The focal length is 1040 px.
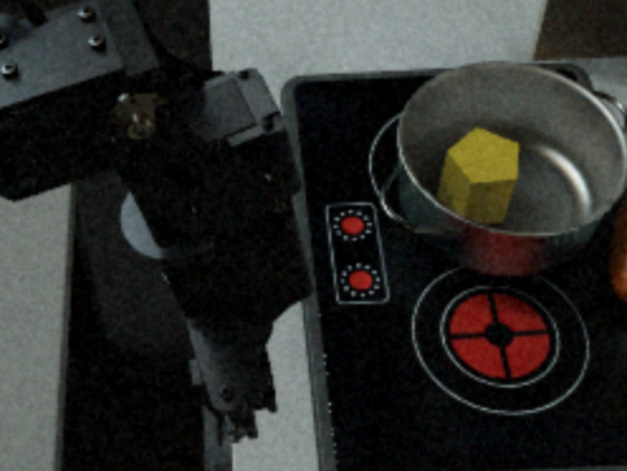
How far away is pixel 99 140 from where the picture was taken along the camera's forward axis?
263 mm

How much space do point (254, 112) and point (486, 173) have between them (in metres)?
0.29

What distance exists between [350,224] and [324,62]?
133mm

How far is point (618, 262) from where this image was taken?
56.3 cm

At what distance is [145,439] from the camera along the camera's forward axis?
111.3 cm

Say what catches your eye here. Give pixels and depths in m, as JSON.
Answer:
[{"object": "pot", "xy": [562, 186], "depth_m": 0.620}, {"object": "yellow block", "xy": [461, 188], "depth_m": 0.578}]

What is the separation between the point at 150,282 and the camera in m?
1.23

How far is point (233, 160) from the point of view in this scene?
0.948ft

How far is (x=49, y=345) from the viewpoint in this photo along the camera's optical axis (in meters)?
0.69

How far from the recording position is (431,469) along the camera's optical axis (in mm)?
515

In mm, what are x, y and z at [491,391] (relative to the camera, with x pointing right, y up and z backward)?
(89, -79, -541)

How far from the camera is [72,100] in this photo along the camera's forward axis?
25.6 centimetres

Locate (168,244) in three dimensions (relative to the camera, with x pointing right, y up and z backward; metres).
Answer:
(-0.045, -0.003, -0.318)
